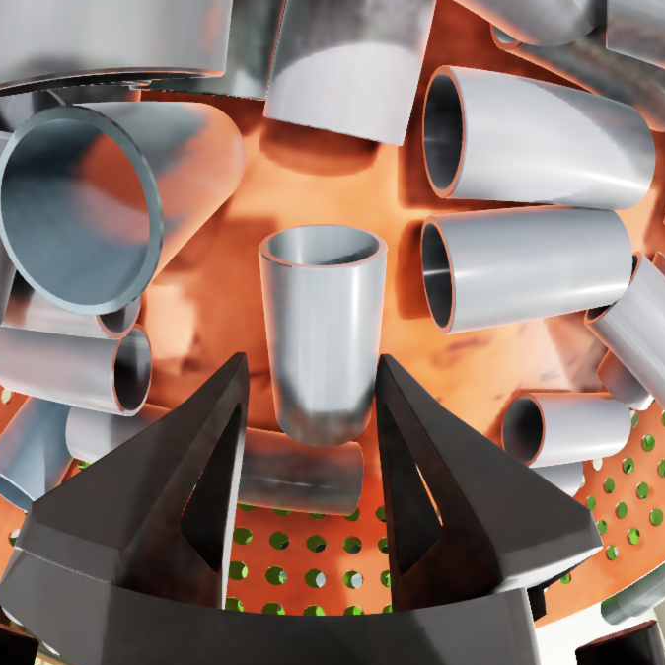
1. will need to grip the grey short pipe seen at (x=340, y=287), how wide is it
Width-wise, the grey short pipe seen at (x=340, y=287) comes in at 0.028 meters.
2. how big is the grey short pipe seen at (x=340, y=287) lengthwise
Based on the photo, the length of the grey short pipe seen at (x=340, y=287) is estimated at 0.063 meters.
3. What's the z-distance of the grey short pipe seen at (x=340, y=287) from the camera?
The camera is separated from the grey short pipe seen at (x=340, y=287) by 0.075 meters.
